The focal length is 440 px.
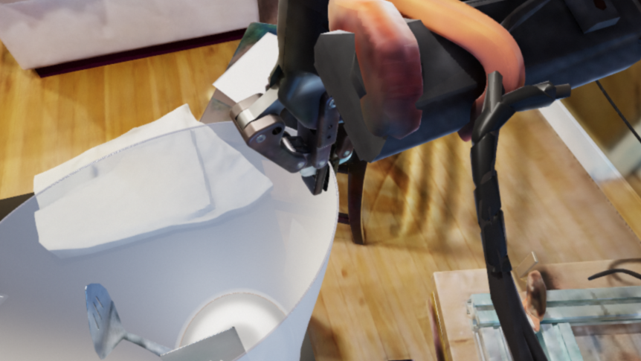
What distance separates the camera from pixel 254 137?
23.5cm

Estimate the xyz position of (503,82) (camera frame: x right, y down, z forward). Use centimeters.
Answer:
(5.5, -3.0, 13.5)

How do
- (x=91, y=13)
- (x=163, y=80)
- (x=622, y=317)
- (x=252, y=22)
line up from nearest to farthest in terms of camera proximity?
1. (x=622, y=317)
2. (x=252, y=22)
3. (x=91, y=13)
4. (x=163, y=80)

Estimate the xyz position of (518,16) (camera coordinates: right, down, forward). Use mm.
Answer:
(64, -53, 145)

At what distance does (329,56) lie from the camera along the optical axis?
14.0cm

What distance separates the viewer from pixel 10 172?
1.636 metres

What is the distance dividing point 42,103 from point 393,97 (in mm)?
2119

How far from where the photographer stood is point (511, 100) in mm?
132

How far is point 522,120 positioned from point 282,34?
178.8cm

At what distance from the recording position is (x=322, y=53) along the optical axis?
143 mm

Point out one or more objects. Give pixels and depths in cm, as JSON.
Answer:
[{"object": "pie server", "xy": [112, 336], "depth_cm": 39.6}]

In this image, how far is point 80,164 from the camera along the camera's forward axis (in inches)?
27.79

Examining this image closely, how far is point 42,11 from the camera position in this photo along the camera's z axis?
1.686 m

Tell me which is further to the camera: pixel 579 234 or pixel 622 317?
pixel 579 234

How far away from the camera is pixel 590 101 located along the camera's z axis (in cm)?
158.5

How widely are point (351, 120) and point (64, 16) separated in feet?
6.550

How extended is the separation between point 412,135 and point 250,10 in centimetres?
199.2

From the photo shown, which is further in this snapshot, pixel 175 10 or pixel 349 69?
pixel 175 10
